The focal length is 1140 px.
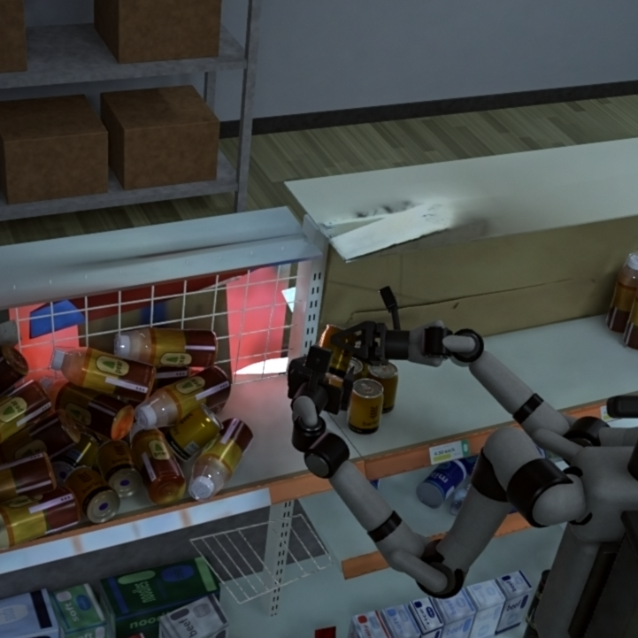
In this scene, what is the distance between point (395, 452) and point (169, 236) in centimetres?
59.6

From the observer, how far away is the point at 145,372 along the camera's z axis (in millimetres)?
2084

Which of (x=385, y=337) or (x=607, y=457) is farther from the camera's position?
(x=385, y=337)

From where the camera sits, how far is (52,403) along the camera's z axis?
2.081m

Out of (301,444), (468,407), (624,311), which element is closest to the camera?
(301,444)

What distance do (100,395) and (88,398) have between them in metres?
0.024

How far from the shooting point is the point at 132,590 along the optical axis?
265.3 centimetres

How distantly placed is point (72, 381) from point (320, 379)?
45.1cm

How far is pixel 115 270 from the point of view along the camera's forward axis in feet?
6.691

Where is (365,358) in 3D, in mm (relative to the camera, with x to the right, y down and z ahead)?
(88, 76, 2180)

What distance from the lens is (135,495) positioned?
203.9cm

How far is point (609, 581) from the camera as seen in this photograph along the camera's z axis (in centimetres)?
177.8

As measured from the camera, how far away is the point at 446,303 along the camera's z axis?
239.8 centimetres

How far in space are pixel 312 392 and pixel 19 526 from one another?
55.7cm

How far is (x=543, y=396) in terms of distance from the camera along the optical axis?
2.397 m

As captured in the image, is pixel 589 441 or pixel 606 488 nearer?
pixel 606 488

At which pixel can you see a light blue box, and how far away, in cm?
[1,622], 254.2 cm

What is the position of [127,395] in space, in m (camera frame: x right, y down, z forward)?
(-0.350, 0.141, 2.088)
